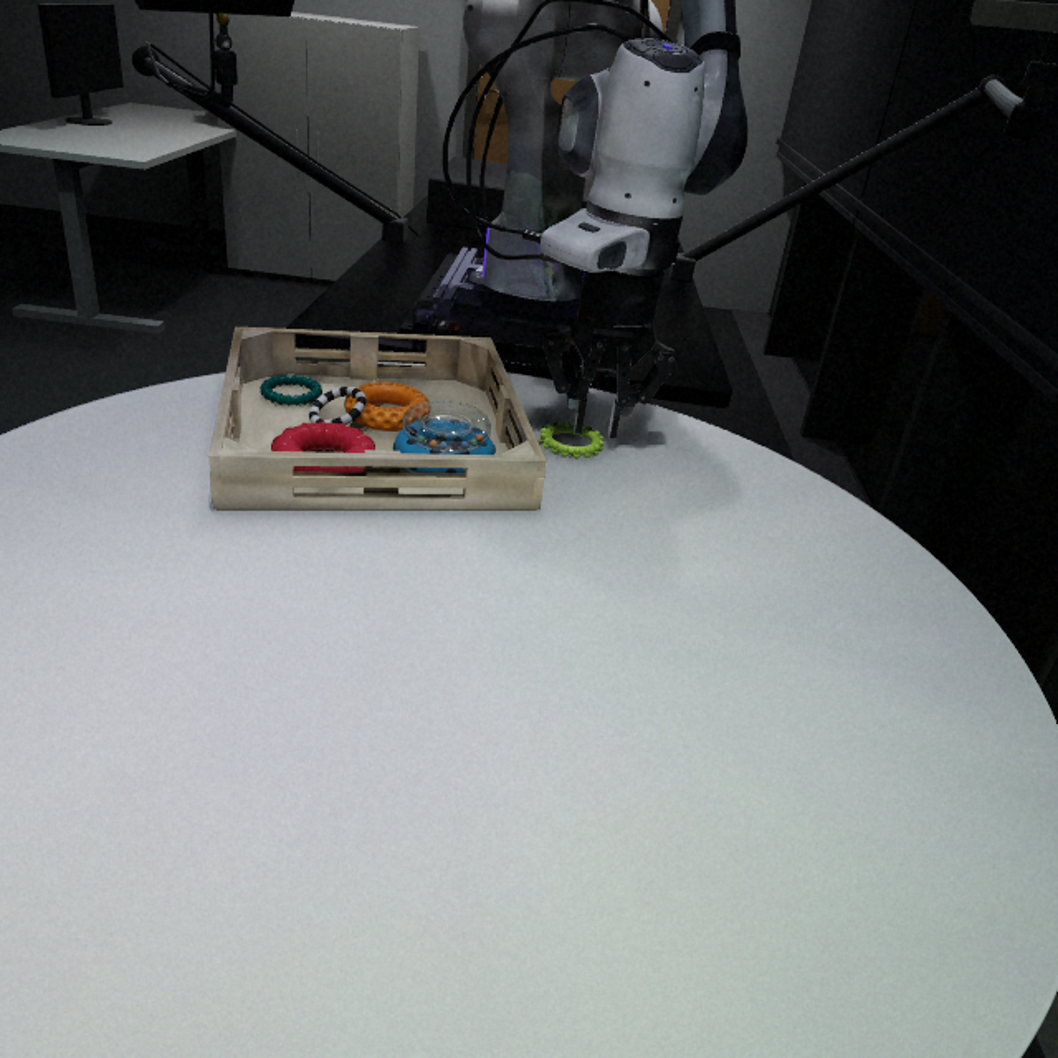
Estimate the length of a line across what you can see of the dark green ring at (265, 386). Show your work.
Actual size ≈ 6.4 cm
Edge pixels: (259, 390), (322, 390)
Apparent size = 322 − 259 = 63 px
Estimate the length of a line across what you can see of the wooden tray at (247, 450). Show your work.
Actual size ≈ 28.1 cm
Edge pixels: (216, 419), (527, 419)
Apparent size = 527 − 216 = 311 px
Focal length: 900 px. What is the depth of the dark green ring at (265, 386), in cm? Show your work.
Depth = focal length × actual size / apparent size = 900 × 6.4 / 63 = 91.4 cm
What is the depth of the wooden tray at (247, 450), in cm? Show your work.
Depth = focal length × actual size / apparent size = 900 × 28.1 / 311 = 81.3 cm
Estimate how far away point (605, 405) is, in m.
1.05
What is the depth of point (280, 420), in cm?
90.8
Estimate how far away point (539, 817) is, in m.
0.52
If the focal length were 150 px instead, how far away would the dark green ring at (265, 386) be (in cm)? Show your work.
Depth = focal length × actual size / apparent size = 150 × 6.4 / 63 = 15.2 cm
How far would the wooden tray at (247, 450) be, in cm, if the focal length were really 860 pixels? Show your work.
Depth = focal length × actual size / apparent size = 860 × 28.1 / 311 = 77.7 cm
